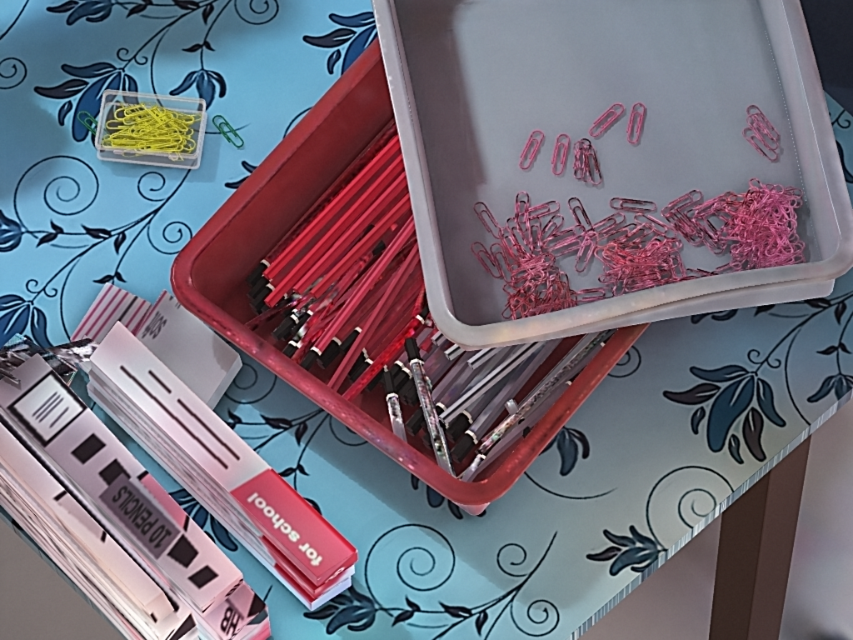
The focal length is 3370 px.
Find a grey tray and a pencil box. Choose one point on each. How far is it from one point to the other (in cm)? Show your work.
Grey tray: pixel (551, 63), depth ≈ 213.3 cm
Pencil box: pixel (240, 482), depth ≈ 204.7 cm
Gap across the image ≈ 32.3 cm
Depth gap = 213.3 - 204.7 = 8.6 cm
Straight-line distance = √(gap across the image² + depth gap²) = √(32.3² + 8.6²) = 33.4 cm
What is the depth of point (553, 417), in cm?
204.0
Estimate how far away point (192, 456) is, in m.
2.056
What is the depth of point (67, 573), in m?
2.076
